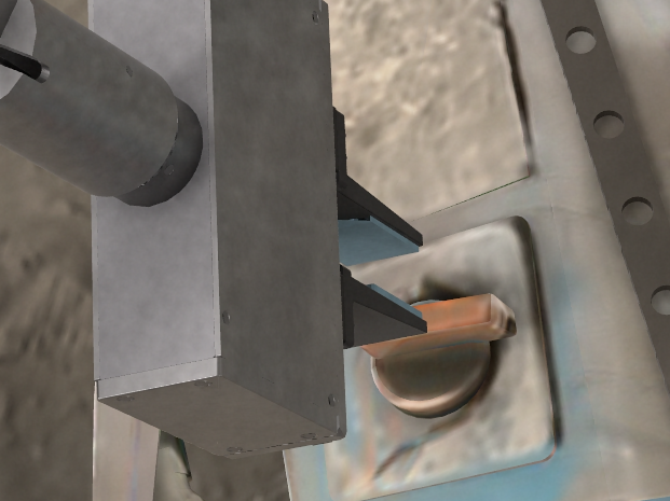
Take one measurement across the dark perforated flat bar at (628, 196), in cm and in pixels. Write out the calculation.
Physical size ≈ 2.0 cm
Opposite edges: (606, 204), (657, 187)
Size in pixels = √((657 − 606)² + (204 − 187)²) = 54 px
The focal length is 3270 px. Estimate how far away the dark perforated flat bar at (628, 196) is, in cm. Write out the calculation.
Distance = focal length × physical size / size in pixels = 3270 × 2.0 / 54 = 121.1 cm
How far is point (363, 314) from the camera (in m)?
1.093
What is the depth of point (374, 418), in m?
1.178
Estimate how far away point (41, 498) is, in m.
2.050
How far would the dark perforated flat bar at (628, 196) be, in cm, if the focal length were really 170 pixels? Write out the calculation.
Distance = focal length × physical size / size in pixels = 170 × 2.0 / 54 = 6.3 cm
